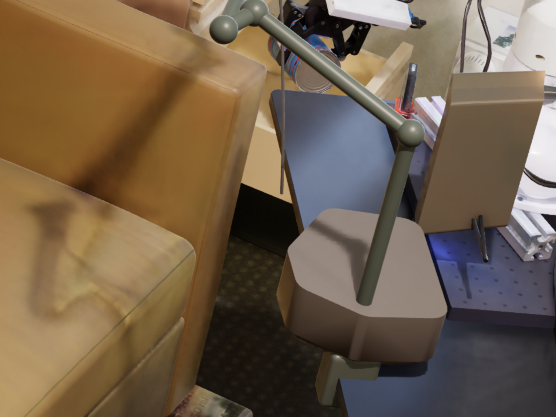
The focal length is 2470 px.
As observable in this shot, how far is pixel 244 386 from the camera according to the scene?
158.61 inches

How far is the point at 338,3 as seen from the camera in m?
3.604

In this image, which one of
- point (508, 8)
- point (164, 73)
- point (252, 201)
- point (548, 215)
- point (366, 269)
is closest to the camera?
point (366, 269)

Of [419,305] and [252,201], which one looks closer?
[419,305]

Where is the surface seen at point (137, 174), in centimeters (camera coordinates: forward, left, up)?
(355.2, 20.2, 5.0)

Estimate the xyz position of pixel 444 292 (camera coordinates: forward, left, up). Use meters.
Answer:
(3.012, -0.203, -0.103)

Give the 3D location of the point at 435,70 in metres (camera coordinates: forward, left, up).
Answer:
(4.070, -0.260, 0.227)

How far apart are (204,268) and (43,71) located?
371 millimetres

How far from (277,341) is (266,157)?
1.652 feet

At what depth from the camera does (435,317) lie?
2822 mm

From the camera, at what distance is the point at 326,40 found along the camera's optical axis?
13.078 ft

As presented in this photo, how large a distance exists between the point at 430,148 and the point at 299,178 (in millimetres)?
199

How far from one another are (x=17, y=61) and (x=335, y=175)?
0.589 meters

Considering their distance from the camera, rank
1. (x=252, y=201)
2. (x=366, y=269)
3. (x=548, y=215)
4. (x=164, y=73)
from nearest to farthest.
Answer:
(x=366, y=269) → (x=548, y=215) → (x=164, y=73) → (x=252, y=201)

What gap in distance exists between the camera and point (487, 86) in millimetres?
2940

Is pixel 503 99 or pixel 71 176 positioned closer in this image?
pixel 503 99

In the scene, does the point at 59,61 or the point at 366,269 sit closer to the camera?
the point at 366,269

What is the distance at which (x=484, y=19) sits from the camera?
308.7cm

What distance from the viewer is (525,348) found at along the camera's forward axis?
297.5 centimetres

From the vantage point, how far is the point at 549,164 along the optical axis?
122.46 inches

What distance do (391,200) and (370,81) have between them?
1135 mm

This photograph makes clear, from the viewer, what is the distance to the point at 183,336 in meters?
3.653

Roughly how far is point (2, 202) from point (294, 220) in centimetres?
92.6
